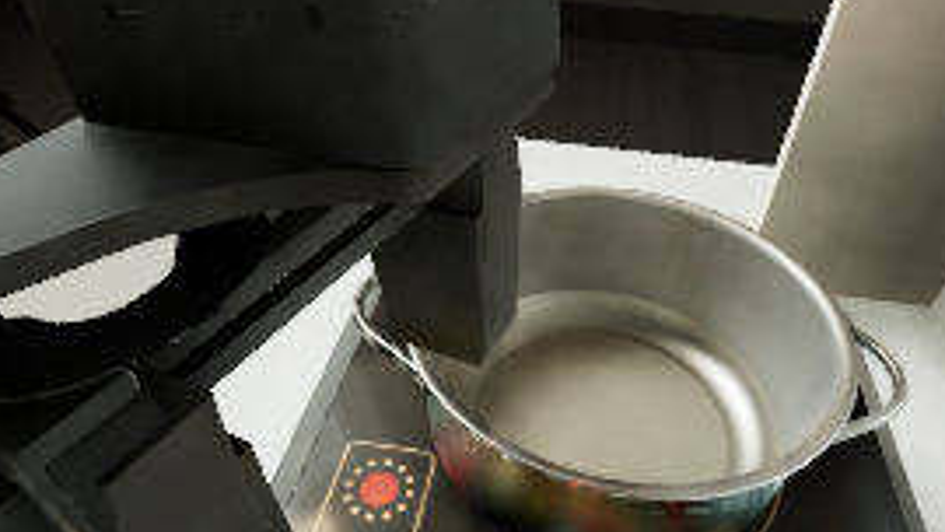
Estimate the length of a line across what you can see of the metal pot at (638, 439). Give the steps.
Real size ≈ 12.2 cm
Edges: (446, 472), (793, 258)
Size in pixels = √((793 - 446)² + (472 - 258)²) = 408 px
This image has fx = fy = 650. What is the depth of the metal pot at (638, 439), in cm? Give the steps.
Depth = focal length × real size / size in pixels = 650 × 12.2 / 408 = 19.4 cm
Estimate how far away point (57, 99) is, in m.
1.589
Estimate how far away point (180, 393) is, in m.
0.063
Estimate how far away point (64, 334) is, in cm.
5.6
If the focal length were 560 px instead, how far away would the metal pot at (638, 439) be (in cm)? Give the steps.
Depth = focal length × real size / size in pixels = 560 × 12.2 / 408 = 16.7 cm
